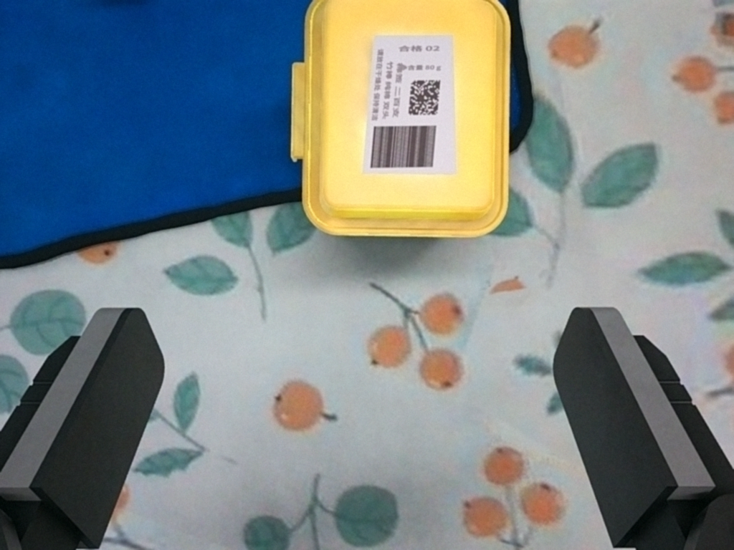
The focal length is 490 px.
Q: how much further is pixel (380,425) than the box near (390,97) from the cam
[mm] Digits only.
A: 75
Q: how much further is pixel (107,6) than pixel (349,9) from the cam
[mm] Digits only.
A: 72
Q: In this image, is pixel (525,242) over 500 millimetres away from the camera? Return a boolean.
A: False
Q: Could you tell me how far apart pixel (525,242) and pixel (231,308) really are? [mm] Digits only.
A: 150
Q: Kindly provide the distance between the box near (390,97) and pixel (349,9). [mm] Digits only.
A: 33
Q: Does the gap between the lens and pixel (403,507) exceed 100 millimetres? Return a boolean.
A: True
